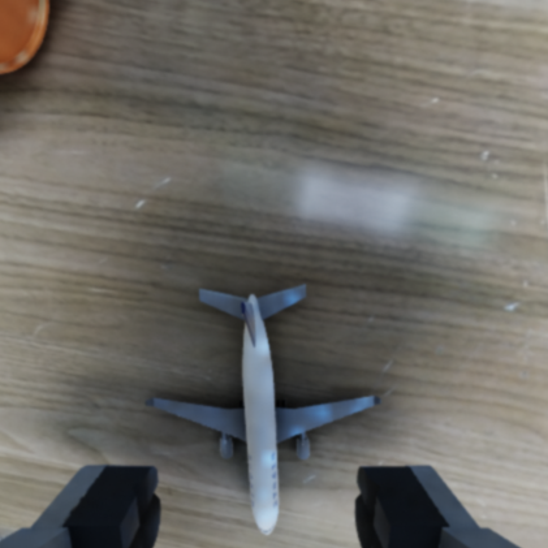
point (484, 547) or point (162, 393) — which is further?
point (162, 393)

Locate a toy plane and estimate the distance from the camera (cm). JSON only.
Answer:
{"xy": [258, 393], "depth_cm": 14.3}

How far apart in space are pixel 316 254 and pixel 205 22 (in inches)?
4.56

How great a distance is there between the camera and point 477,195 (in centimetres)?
15.9

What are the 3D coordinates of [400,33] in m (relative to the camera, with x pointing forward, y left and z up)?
(0.157, -0.054, 0.101)

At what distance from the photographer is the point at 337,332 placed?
165mm

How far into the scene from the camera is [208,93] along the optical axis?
0.163m

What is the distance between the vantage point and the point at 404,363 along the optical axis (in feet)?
0.539

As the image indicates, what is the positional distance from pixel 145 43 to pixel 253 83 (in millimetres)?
54

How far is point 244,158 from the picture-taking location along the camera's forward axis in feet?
0.537

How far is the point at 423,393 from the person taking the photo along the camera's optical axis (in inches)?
6.48

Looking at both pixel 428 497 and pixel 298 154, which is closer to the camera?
pixel 428 497

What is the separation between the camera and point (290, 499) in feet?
0.565

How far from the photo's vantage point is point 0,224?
172mm

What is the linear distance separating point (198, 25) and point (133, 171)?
71 millimetres

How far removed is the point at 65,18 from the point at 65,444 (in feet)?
0.749

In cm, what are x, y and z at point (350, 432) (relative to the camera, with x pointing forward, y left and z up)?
(16.8, -4.4, -9.3)
